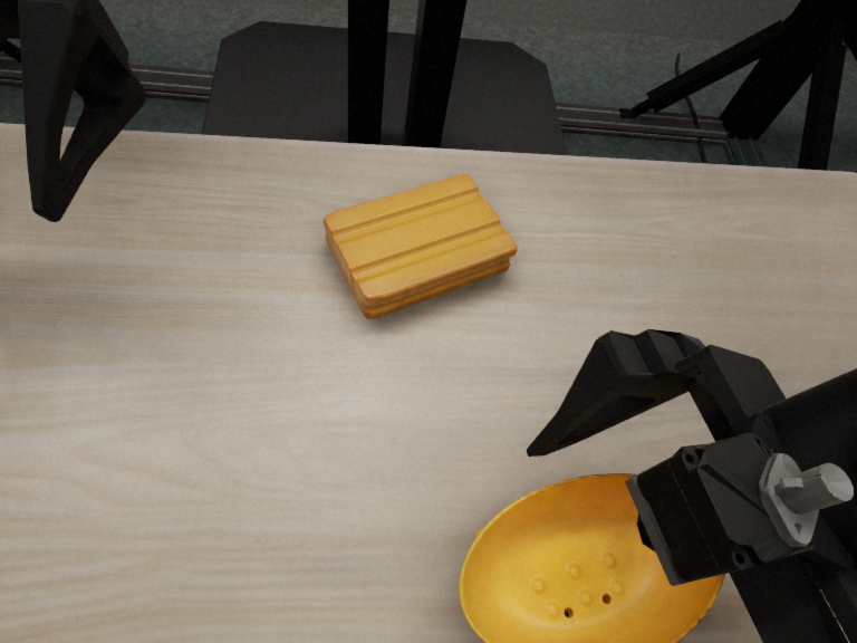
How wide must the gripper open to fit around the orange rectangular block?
Roughly 74 millimetres.
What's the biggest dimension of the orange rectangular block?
I make the orange rectangular block about 109 millimetres.
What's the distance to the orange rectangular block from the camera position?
Around 362 millimetres.
